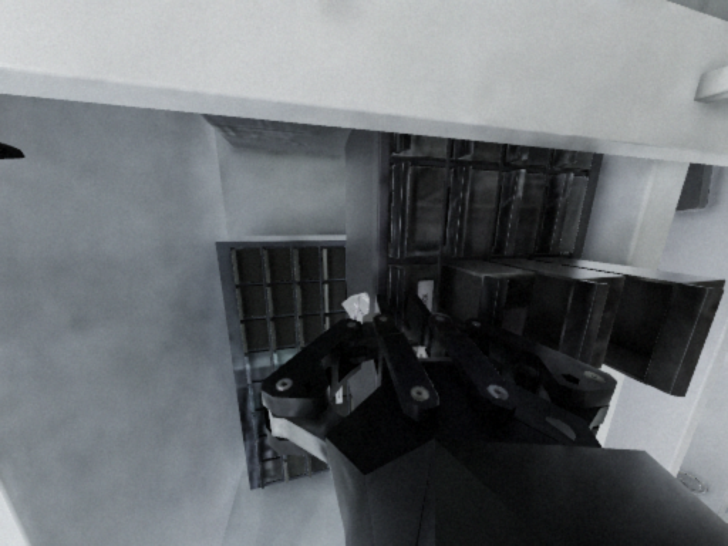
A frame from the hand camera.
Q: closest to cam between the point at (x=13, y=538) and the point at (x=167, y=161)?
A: The point at (x=13, y=538).
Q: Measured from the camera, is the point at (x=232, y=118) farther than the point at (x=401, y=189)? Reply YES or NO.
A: YES.
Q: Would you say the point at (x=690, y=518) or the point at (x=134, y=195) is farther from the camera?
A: The point at (x=134, y=195).
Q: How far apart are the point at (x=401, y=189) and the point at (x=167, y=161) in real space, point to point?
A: 0.325 metres.
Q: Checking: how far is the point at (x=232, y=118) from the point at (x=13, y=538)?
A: 0.423 metres.
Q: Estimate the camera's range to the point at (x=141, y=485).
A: 0.224 metres.
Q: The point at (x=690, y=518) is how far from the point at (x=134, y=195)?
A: 0.368 metres.
